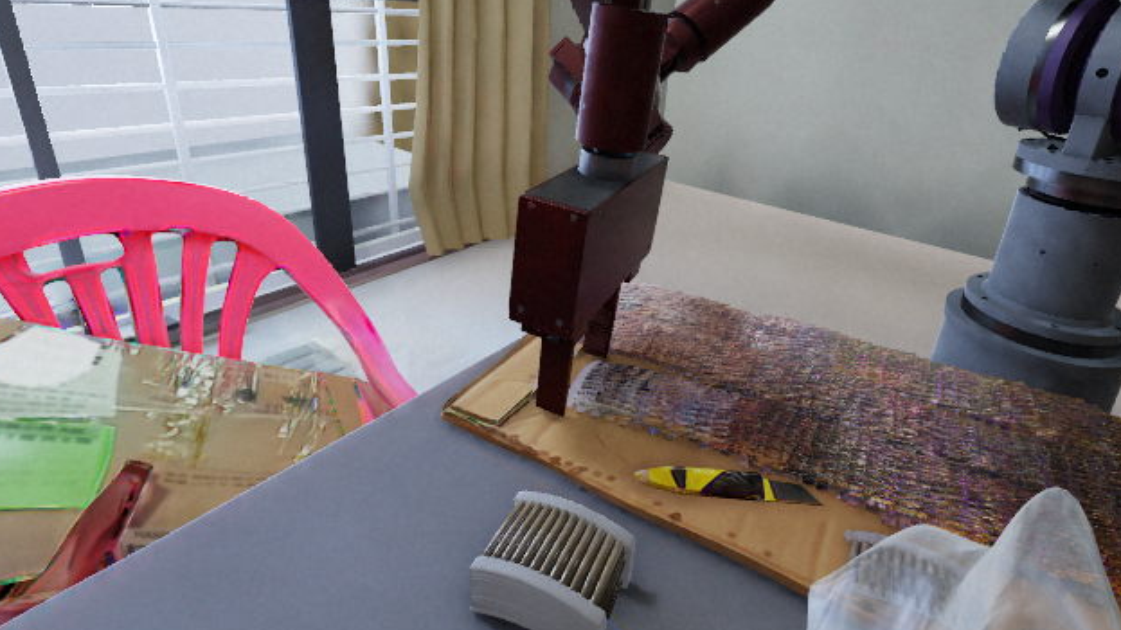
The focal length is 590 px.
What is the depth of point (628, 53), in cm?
34.3
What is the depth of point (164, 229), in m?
0.704
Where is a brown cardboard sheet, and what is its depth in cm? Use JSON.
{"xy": [499, 398], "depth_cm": 43.5}
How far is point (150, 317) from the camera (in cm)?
70.1
